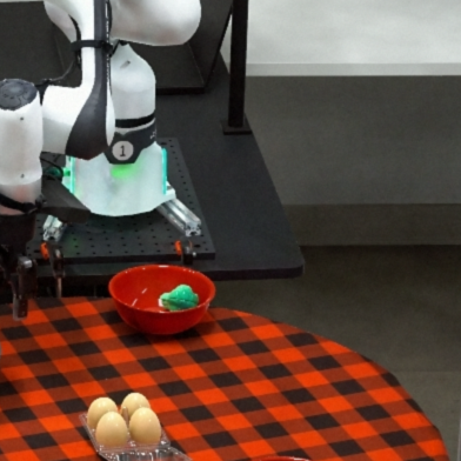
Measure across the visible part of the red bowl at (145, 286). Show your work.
True span ≈ 14.9 cm
Edges: (112, 299), (211, 299)
Apparent span = 211 − 112 = 99 px
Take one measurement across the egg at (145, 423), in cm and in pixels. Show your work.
True span ≈ 4.9 cm
Edges: (145, 408), (145, 443)
Apparent span = 443 − 408 = 35 px
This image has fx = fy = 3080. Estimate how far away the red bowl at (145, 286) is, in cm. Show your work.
Depth = focal length × true span / apparent span = 3080 × 14.9 / 99 = 463.6 cm
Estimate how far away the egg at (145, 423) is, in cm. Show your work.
Depth = focal length × true span / apparent span = 3080 × 4.9 / 35 = 431.2 cm
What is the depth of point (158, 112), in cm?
538.6
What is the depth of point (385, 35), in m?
5.814
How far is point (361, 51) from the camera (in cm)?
574.1
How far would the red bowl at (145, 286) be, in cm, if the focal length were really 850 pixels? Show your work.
Depth = focal length × true span / apparent span = 850 × 14.9 / 99 = 127.9 cm
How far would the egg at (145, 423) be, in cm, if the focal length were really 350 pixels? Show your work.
Depth = focal length × true span / apparent span = 350 × 4.9 / 35 = 49.0 cm
